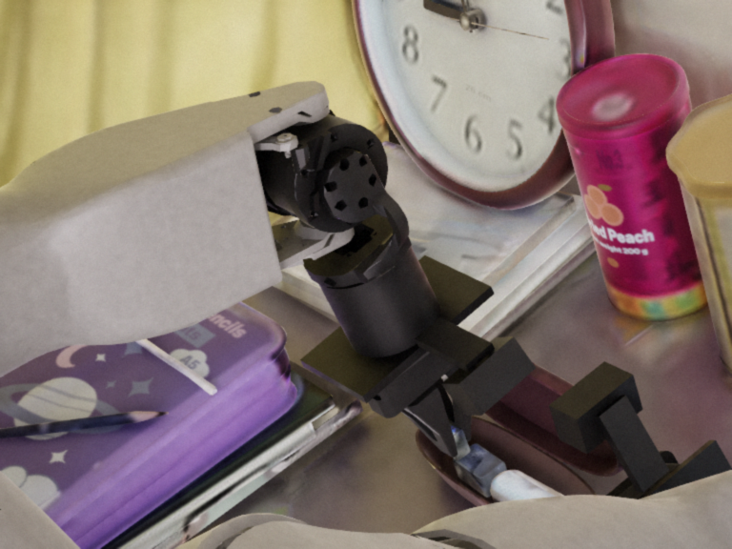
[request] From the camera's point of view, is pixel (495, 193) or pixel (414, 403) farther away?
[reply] Pixel (495, 193).
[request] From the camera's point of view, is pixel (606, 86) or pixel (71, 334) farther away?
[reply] Pixel (606, 86).
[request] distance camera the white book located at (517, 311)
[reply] 4.7 ft.
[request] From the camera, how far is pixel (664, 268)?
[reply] 4.5 ft.
